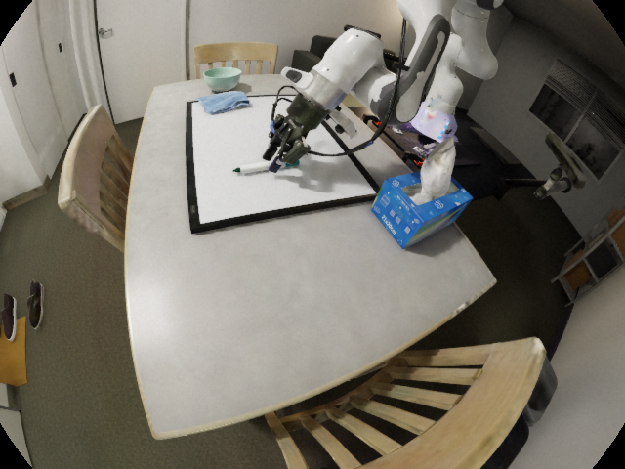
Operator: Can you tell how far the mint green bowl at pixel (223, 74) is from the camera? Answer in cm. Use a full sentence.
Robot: The distance from the camera to the mint green bowl at pixel (223, 74) is 84.3 centimetres.
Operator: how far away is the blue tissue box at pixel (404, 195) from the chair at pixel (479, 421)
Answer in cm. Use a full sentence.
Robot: A straight line from the chair at pixel (479, 421) to the blue tissue box at pixel (404, 195) would be 40.9 centimetres long.
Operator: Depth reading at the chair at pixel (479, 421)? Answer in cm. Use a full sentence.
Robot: From the look of it, the chair at pixel (479, 421) is 20.7 centimetres from the camera.
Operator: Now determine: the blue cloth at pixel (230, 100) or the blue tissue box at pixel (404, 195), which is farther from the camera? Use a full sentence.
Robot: Between the blue cloth at pixel (230, 100) and the blue tissue box at pixel (404, 195), the one lying at greater depth is the blue cloth.
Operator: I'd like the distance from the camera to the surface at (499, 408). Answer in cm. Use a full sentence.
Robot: The estimated depth of the surface at (499, 408) from the camera is 20.5 centimetres.
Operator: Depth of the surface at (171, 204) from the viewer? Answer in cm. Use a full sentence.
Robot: The distance from the camera to the surface at (171, 204) comes out to 45.9 centimetres.
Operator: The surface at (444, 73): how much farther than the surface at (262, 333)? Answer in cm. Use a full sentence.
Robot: Relative to the camera, the surface at (444, 73) is deeper than the surface at (262, 333) by 27.9 centimetres.
